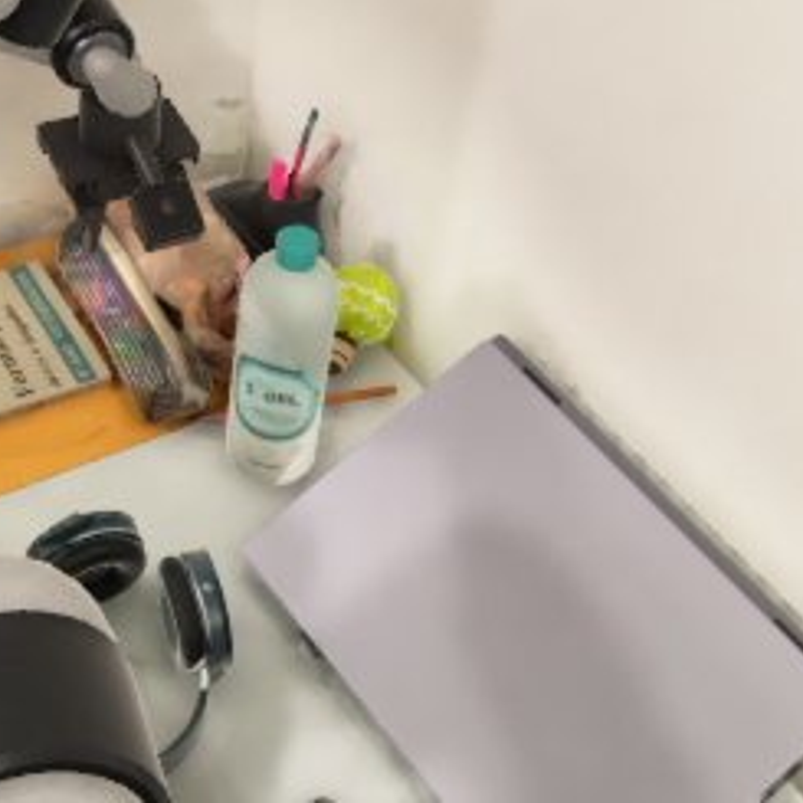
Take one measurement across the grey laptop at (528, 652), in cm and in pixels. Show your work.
Real span ≈ 23.9 cm
Edges: (413, 768), (676, 505)
Span in pixels = sqrt((676 - 413)^2 + (768 - 505)^2) = 372 px
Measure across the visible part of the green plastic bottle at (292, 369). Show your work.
Real span ≈ 6.6 cm
Edges: (233, 362), (327, 374)
Span in pixels = sqrt((327 - 233)^2 + (374 - 362)^2) = 95 px
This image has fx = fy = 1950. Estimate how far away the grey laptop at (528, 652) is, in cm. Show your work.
Distance from the camera = focal length * real span / span in pixels = 1950 * 23.9 / 372 = 125.3 cm
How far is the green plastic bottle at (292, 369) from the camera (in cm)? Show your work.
Distance from the camera = focal length * real span / span in pixels = 1950 * 6.6 / 95 = 135.5 cm
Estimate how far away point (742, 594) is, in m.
1.228
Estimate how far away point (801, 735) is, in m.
1.172
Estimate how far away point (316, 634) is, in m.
1.296
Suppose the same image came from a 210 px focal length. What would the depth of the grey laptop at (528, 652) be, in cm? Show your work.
Distance from the camera = focal length * real span / span in pixels = 210 * 23.9 / 372 = 13.5 cm
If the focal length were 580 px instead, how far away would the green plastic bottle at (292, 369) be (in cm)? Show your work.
Distance from the camera = focal length * real span / span in pixels = 580 * 6.6 / 95 = 40.3 cm
